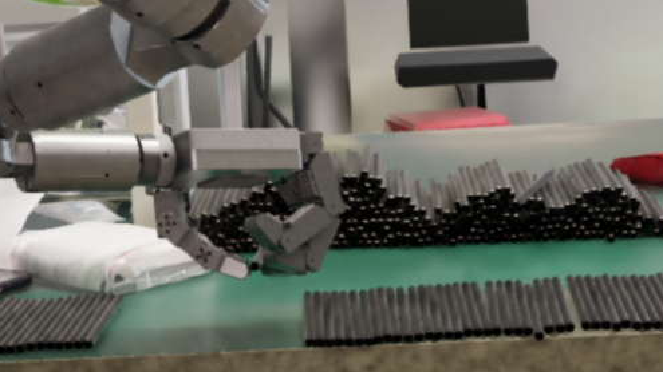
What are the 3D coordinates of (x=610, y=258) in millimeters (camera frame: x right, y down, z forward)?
(267, 70, 1732)

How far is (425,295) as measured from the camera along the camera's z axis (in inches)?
62.59

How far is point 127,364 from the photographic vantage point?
4.805 ft

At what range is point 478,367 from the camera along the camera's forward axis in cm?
145.9

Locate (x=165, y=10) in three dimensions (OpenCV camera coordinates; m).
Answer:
(-0.109, -0.116, 1.175)

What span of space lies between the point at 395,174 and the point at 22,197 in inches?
16.03

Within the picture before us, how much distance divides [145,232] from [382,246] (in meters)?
0.251

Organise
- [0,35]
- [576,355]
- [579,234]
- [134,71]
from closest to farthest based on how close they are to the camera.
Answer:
[134,71], [0,35], [576,355], [579,234]

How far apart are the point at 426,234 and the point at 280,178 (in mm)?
334

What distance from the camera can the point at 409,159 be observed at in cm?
241.4

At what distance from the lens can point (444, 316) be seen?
4.945 ft

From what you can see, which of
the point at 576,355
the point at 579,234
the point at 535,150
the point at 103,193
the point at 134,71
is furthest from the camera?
the point at 535,150

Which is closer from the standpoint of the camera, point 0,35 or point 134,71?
point 134,71

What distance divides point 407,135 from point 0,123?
1338mm

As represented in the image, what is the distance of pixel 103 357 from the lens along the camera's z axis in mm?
1464

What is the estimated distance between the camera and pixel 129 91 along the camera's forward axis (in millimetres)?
1270

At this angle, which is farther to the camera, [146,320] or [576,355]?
[146,320]

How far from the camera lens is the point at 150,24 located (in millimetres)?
1188

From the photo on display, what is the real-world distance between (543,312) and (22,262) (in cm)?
55.1

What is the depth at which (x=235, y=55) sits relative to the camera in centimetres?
122.4

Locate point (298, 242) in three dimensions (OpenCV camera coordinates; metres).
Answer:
(-0.027, 0.046, 1.456)

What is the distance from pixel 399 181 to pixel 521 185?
0.130 meters

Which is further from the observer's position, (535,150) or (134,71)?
(535,150)
